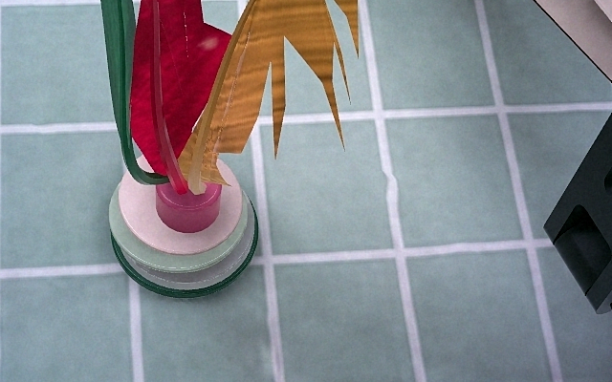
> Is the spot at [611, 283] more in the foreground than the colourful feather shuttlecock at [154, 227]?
Yep.
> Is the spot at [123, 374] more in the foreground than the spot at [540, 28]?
Yep.
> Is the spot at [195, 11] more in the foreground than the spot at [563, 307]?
Yep.
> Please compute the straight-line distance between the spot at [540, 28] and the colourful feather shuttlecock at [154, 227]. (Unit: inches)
Roughly 5.9 in.
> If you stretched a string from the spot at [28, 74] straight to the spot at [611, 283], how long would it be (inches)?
Roughly 7.7 in.
